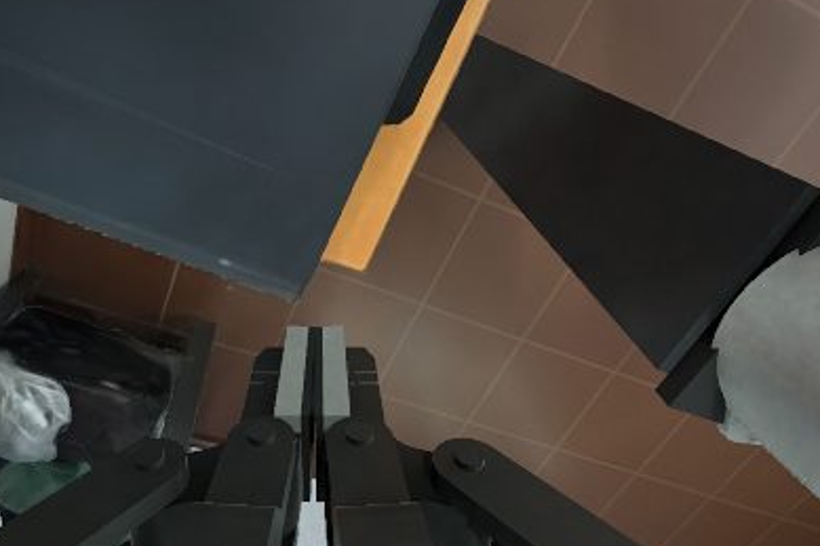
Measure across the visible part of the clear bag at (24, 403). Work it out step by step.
True size ≈ 18.9 cm
Opposite edges: (13, 354), (39, 461)
Size in the image = √((39 - 13)² + (461 - 354)²) = 110 px
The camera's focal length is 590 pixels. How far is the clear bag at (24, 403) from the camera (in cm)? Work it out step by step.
Distance from the camera = focal length × true size / size in the image = 590 × 18.9 / 110 = 101.4 cm
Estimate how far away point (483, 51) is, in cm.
90.9
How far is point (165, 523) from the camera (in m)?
0.10
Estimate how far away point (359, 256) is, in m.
0.46
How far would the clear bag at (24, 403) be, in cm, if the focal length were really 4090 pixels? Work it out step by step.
Distance from the camera = focal length × true size / size in the image = 4090 × 18.9 / 110 = 702.7 cm
